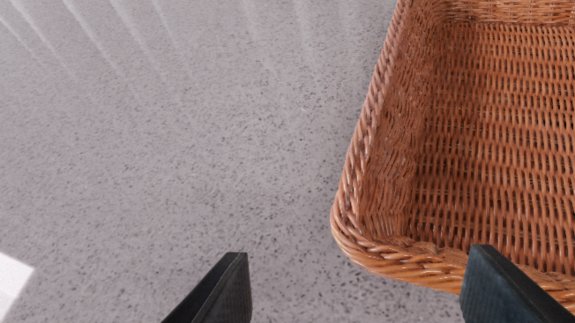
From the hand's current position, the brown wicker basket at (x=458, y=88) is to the right.
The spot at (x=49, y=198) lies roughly 36.0 cm from the fingertips.
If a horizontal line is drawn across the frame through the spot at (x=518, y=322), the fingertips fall above it.
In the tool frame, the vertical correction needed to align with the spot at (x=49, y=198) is 10.8 cm down.
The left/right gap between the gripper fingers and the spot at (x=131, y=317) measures 14.9 cm left.
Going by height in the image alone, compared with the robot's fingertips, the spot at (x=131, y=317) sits lower.
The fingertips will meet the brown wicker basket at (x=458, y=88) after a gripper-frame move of 10.7 cm right, 1.4 cm down and 24.8 cm forward.
